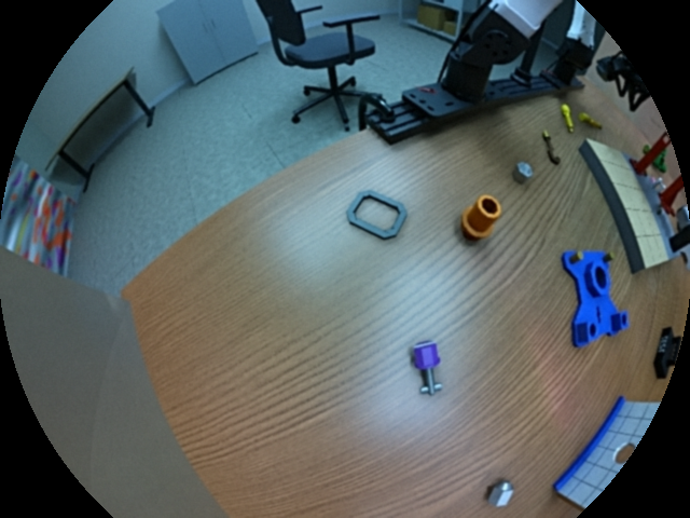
the purple knob near [423, 353] z distance from camera ... 17.6 cm
the faceplate near [589, 314] distance from lens ... 17.3 cm
camera-nearest of the coupling near [475, 219] and the rectangular board near [588, 150] ... the coupling
spatial distance the coupling near [475, 219] to the purple knob near [423, 353] ... 12.9 cm
farther item, the spot at pixel [367, 97] vs the spot at pixel [396, 260] ... the spot at pixel [367, 97]
